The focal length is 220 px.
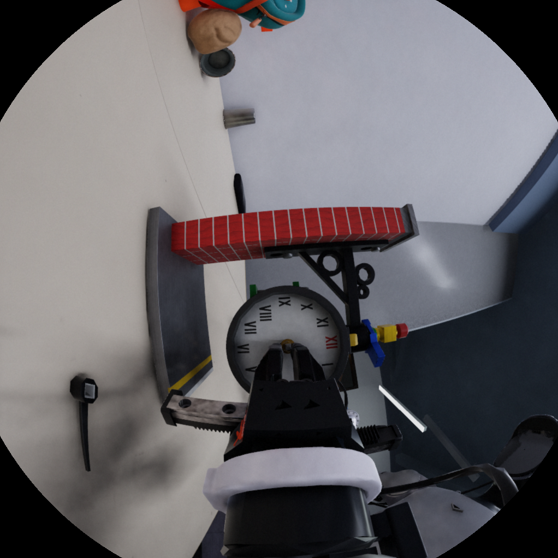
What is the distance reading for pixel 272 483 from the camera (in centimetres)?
4.1

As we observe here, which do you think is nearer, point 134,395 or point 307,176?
point 134,395

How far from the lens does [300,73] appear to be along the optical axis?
39.8 cm

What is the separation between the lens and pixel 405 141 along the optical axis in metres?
0.59

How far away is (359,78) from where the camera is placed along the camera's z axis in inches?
15.72

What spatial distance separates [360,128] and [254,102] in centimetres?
34.0

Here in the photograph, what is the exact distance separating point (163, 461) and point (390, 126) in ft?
2.92

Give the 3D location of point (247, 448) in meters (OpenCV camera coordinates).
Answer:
(-0.011, 0.060, 0.061)

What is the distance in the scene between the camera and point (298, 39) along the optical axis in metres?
0.30

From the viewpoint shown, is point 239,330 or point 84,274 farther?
point 239,330

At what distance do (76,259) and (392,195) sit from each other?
40.86 inches

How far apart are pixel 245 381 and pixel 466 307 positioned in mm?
1740

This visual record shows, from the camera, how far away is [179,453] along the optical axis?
0.13 meters

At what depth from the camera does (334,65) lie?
371 mm

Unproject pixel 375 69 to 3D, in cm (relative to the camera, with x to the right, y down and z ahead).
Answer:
(26.4, -57.3, 36.6)

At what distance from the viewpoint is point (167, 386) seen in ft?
0.42

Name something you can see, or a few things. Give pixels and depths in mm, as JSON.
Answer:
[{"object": "blue forked bar", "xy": [373, 348], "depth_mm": 170}, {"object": "bracket", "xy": [332, 249], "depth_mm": 194}]
